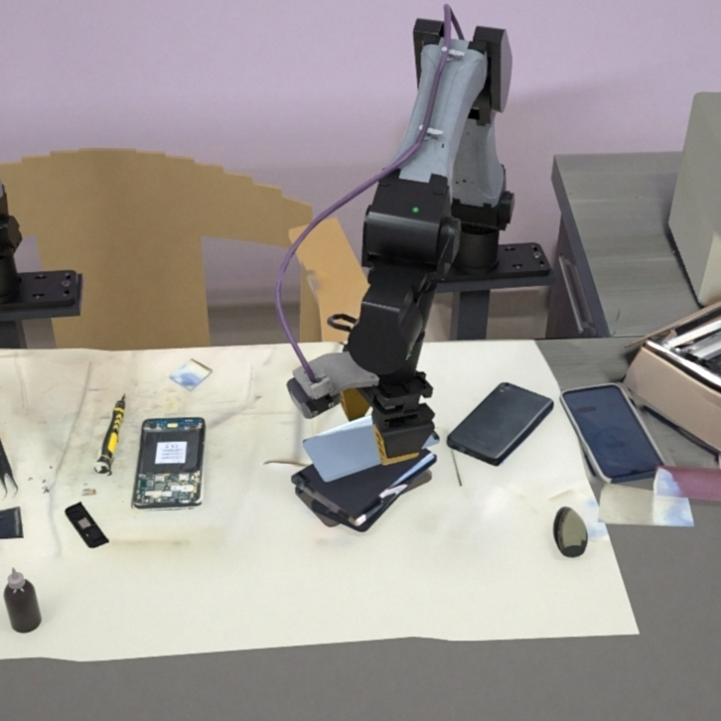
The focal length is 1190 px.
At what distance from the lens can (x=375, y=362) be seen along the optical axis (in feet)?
3.52

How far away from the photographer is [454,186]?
4.738 ft

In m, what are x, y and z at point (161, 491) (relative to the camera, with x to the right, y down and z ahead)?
(-0.207, 0.136, 1.246)

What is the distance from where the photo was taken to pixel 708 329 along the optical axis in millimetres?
1363

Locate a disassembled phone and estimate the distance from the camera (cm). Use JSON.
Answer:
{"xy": [181, 454], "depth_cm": 129.6}

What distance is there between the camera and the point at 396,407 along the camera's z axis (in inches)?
45.65

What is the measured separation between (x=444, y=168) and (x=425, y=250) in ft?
0.28

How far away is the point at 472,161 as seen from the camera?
1.38 meters

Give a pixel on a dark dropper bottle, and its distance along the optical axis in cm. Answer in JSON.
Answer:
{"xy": [26, 620], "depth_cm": 109.4}

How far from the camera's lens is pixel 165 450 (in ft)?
4.27

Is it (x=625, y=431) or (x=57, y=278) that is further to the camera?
(x=57, y=278)

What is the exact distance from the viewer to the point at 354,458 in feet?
3.98

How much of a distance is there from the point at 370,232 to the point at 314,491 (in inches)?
11.38

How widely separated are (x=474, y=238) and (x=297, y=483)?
467 mm

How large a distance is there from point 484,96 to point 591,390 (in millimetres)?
367

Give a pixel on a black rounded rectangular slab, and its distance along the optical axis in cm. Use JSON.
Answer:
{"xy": [472, 437], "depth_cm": 131.3}

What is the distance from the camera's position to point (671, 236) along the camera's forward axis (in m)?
1.67

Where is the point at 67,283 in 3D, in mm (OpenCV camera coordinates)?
(-373, -98, 1531)

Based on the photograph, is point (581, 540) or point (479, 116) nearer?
point (581, 540)

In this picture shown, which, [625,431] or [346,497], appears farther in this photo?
[625,431]
